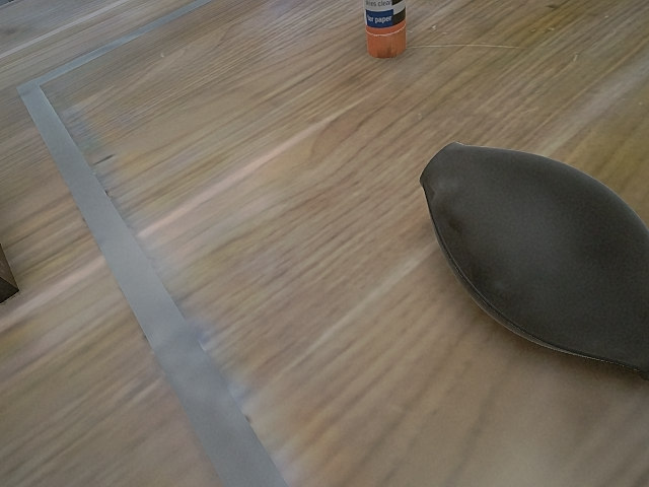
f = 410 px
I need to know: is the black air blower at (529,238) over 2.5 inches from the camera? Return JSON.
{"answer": true}

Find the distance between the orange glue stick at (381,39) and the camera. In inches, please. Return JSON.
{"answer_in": 10}

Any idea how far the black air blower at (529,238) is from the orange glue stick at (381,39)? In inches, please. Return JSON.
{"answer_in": 8}

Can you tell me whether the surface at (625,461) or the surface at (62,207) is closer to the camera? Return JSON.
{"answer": "surface at (625,461)"}

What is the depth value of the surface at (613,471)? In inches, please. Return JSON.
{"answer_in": 5}

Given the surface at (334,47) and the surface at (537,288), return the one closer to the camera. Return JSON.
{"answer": "surface at (537,288)"}

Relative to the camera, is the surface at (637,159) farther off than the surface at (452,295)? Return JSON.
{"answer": true}

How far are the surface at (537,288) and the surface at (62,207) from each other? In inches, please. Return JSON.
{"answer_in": 10}

